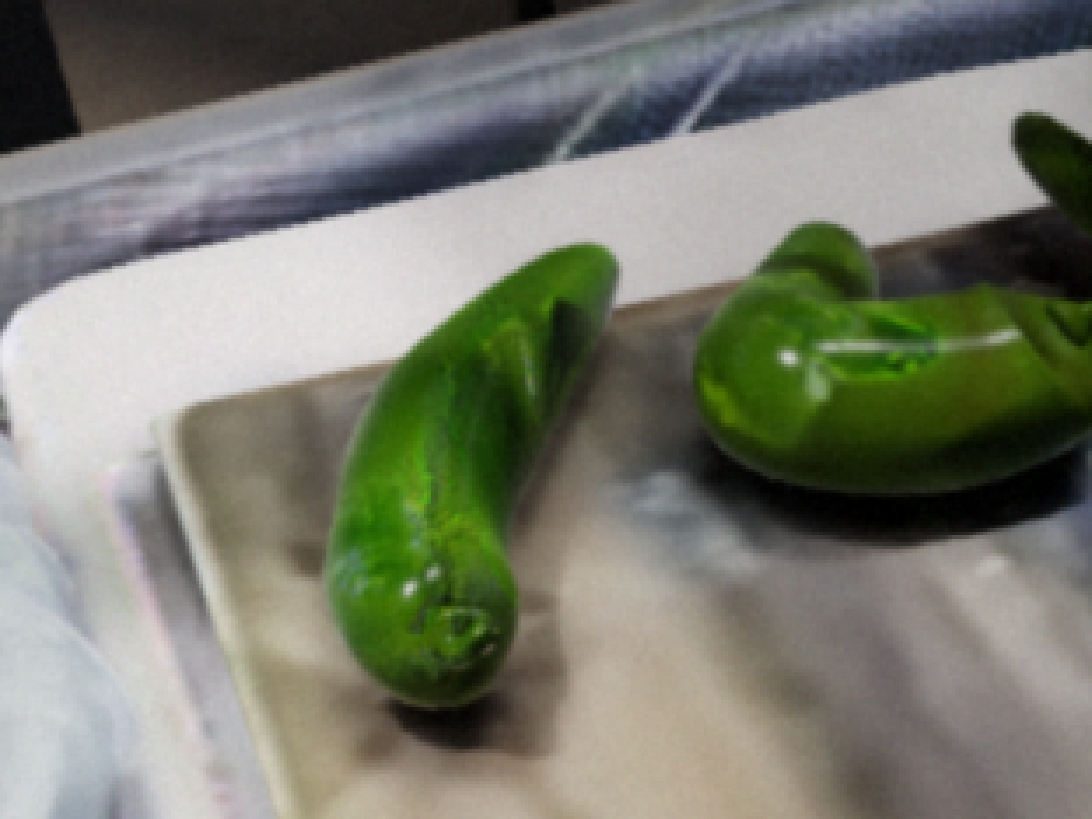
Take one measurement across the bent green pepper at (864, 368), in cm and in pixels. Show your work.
Physical span ≈ 8.4 cm
Endpoints: (707, 323), (1091, 433)
Span in pixels = √((1091 − 707)² + (433 − 323)²) = 399 px
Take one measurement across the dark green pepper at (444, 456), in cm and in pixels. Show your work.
Physical span ≈ 3.8 cm
Endpoints: (353, 429), (531, 482)
Span in pixels = √((531 − 353)² + (482 − 429)²) = 186 px
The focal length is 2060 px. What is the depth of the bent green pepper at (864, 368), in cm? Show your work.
Depth = focal length × physical span / span in pixels = 2060 × 8.4 / 399 = 43.4 cm
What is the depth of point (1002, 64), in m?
0.628
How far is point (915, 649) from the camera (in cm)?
40.3
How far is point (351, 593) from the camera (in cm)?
37.6
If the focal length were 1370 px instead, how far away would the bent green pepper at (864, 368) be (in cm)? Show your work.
Depth = focal length × physical span / span in pixels = 1370 × 8.4 / 399 = 28.8 cm
